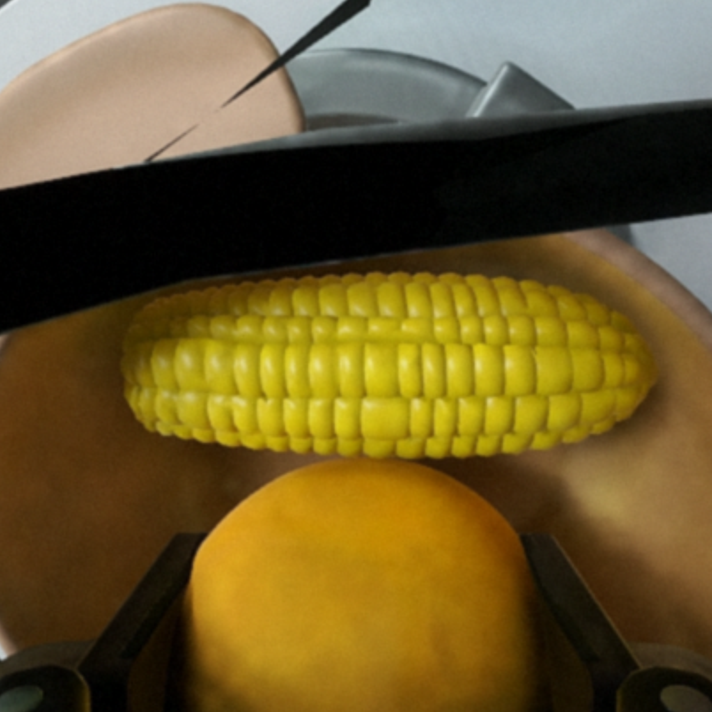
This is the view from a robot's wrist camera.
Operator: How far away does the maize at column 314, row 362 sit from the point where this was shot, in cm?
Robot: 9.4 cm
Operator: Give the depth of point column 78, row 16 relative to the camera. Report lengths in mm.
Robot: 133 mm
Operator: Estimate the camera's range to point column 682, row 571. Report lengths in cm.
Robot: 10.8 cm
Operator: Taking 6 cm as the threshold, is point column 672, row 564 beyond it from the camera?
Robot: yes
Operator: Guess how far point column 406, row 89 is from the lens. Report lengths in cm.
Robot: 12.3 cm
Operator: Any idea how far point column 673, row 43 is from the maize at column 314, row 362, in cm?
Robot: 10.5 cm
